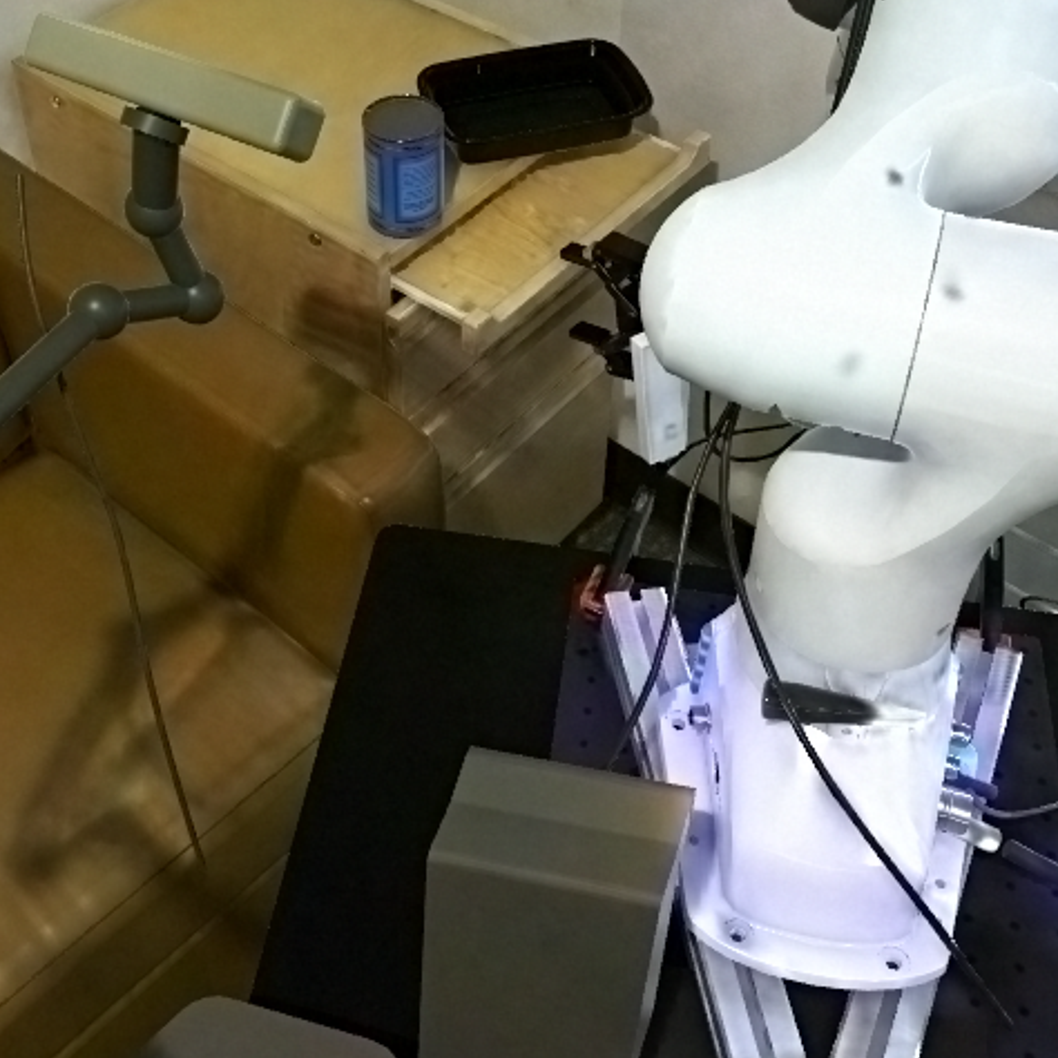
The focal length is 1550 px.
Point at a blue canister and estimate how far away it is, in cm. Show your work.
Location: (389, 197)
Endpoints: (402, 94), (402, 238)
Apparent size = 238 - 94 = 144 px
Physical size ≈ 13.4 cm
Depth = focal length * physical size / apparent size = 1550 * 13.4 / 144 = 144.2 cm
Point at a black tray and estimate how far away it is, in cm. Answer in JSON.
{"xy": [552, 101], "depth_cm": 161.2}
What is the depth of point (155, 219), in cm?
79.4
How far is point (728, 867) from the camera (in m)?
0.84
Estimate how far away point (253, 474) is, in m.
1.38
